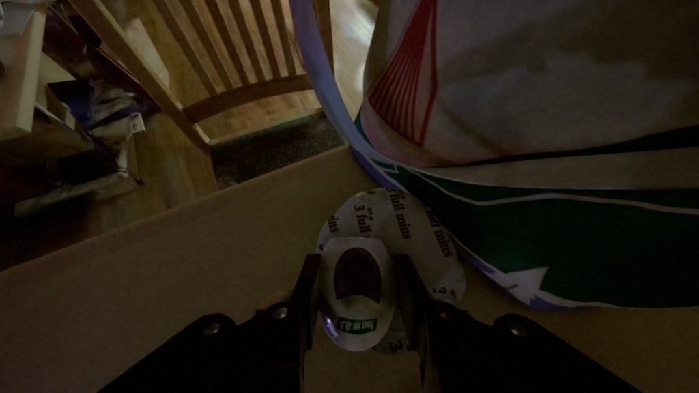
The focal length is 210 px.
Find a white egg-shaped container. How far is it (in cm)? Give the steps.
Position in the image: (343, 309)
Edge pixels: (319, 292), (395, 295)
Apparent size = √((395 − 319)² + (295 − 292)²) = 76 px
Physical size ≈ 3.6 cm
Distance from the camera = focal length × physical size ÷ apparent size = 210 × 3.6 ÷ 76 = 9.9 cm
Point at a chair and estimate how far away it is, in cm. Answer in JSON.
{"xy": [286, 134], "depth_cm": 67.8}
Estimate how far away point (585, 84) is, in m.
0.084
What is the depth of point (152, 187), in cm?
106.1
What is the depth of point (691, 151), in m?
0.069
